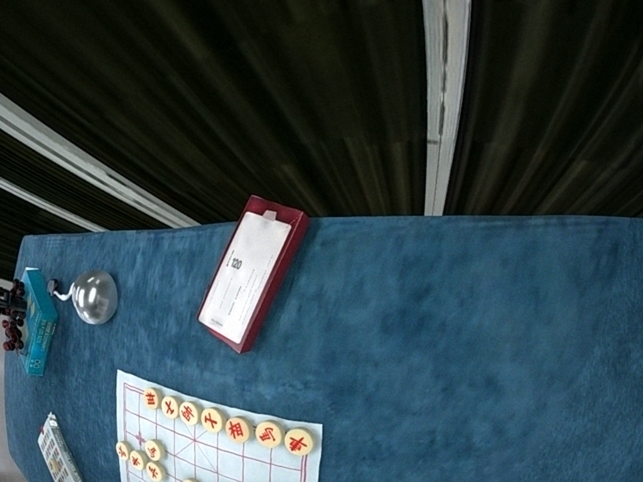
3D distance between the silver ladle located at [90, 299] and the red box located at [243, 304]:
0.23 m.
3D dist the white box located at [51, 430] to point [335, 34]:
0.67 m.
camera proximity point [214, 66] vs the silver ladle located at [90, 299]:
Point [214, 66].
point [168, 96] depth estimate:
0.24 m.
